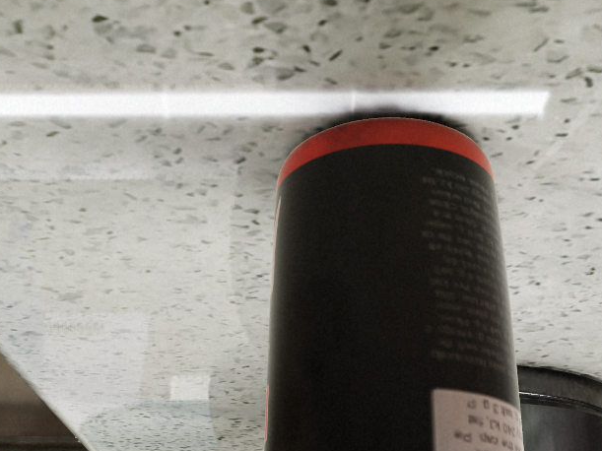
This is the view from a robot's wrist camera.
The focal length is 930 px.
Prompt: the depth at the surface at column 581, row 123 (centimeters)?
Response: 20.3 cm.

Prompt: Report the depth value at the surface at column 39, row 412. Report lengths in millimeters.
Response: 642 mm.

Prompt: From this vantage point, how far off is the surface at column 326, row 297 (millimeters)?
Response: 181 mm.

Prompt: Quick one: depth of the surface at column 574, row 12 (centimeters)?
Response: 17.1 cm.

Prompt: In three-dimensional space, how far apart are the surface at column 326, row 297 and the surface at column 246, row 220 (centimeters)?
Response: 6.8 cm.

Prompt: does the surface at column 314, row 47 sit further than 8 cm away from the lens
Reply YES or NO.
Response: YES.

